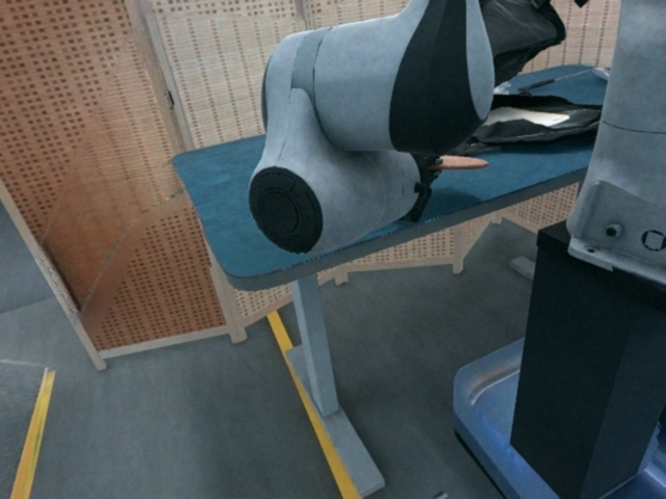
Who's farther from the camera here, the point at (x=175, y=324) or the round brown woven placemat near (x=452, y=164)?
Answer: The point at (x=175, y=324)
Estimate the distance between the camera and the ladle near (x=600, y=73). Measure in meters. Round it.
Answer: Approximately 1.3 m
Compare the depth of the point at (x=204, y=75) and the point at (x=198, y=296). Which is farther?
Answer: The point at (x=198, y=296)
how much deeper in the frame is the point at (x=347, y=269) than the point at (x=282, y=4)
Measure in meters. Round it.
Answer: Approximately 0.5 m
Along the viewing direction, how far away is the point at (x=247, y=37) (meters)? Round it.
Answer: Approximately 1.3 m
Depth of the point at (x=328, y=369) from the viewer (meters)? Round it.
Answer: Approximately 1.2 m
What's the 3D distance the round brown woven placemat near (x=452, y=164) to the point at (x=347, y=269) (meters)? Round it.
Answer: Approximately 1.2 m
